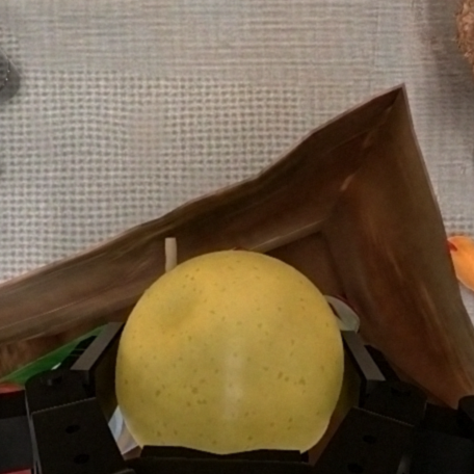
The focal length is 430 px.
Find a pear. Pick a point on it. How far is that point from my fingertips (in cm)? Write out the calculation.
Where the fingertips would meet: at (230, 352), depth ~ 15.1 cm
Pear: at (203, 378), depth ~ 10.8 cm
Ahead = object depth - fingertip depth = 10.8 - 15.1 = -4.3 cm
Right of the fingertips ~ -0.6 cm
Down from the fingertips ~ -0.4 cm
Straight-line distance = sqrt(ahead**2 + right**2 + down**2) = sqrt((-4.3)**2 + (-0.6)**2 + (-0.4)**2) = 4.4 cm
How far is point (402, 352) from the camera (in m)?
0.258
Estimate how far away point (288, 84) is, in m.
0.416
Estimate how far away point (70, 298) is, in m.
0.227
